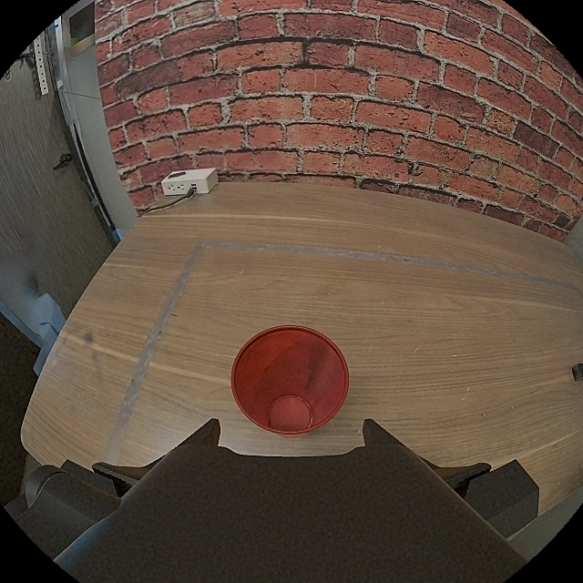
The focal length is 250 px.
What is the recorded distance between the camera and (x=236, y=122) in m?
0.493

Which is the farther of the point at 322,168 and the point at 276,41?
the point at 322,168

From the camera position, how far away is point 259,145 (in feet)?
1.770

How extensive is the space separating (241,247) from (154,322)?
0.655ft

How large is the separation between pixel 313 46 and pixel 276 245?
44.5 centimetres

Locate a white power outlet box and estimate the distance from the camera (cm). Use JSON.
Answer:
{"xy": [204, 181], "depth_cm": 54.5}

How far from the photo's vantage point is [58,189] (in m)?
1.012

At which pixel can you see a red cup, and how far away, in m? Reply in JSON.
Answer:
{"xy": [302, 380], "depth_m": 0.231}

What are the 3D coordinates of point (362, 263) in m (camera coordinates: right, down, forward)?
(0.120, -0.047, 0.409)

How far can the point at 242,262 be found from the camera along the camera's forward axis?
1.340 ft

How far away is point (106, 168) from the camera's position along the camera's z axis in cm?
124.7

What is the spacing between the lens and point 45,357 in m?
0.920

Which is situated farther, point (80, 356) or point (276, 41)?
point (276, 41)

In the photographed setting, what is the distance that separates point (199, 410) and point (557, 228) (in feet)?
3.809

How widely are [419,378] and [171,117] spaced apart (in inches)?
29.71

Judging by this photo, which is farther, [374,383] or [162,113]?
[162,113]

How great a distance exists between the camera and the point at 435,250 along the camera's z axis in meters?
0.439

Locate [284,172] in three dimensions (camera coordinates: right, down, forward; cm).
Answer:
(-1.8, -30.8, 59.2)

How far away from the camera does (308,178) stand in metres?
0.598
